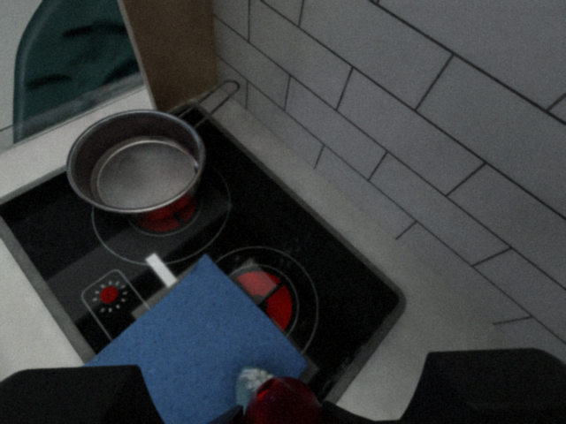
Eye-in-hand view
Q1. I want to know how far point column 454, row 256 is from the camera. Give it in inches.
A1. approx. 9.1 inches

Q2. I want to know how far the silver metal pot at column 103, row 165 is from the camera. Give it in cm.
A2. approx. 25.7 centimeters

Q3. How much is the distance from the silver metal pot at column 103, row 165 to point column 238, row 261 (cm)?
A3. approx. 14.4 centimeters

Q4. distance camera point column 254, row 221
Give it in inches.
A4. approx. 10.0 inches

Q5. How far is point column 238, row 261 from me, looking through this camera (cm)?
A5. approx. 23.5 centimeters

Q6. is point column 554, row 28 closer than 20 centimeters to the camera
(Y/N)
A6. Y

